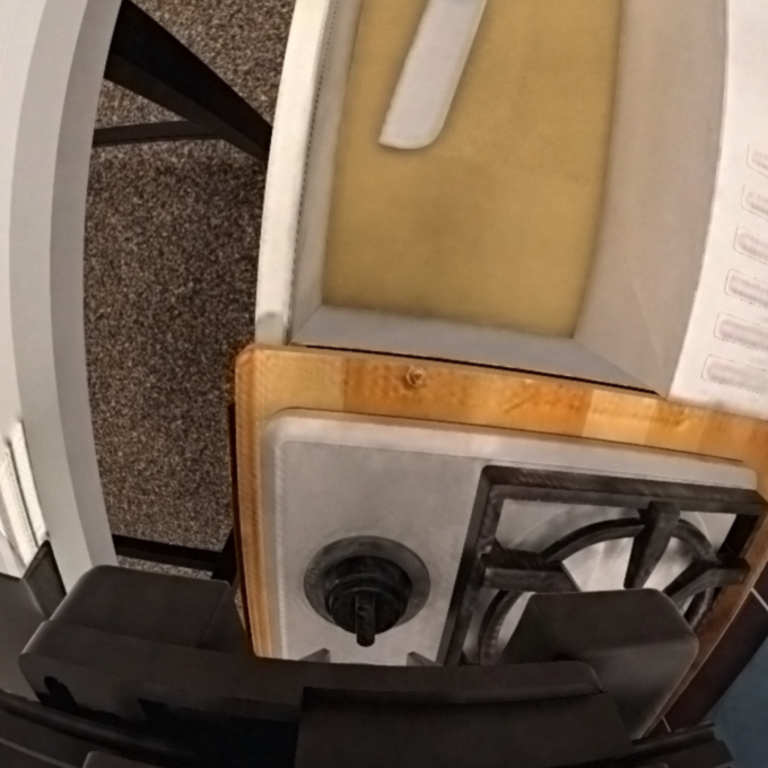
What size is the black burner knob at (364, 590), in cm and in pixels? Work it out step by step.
Actual size ≈ 3.2 cm
Opposite edges: (336, 562), (396, 623)
Size in pixels = √((396 - 336)² + (623 - 562)²) = 86 px
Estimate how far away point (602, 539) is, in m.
0.16
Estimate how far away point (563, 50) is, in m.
0.18
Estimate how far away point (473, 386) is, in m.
0.16
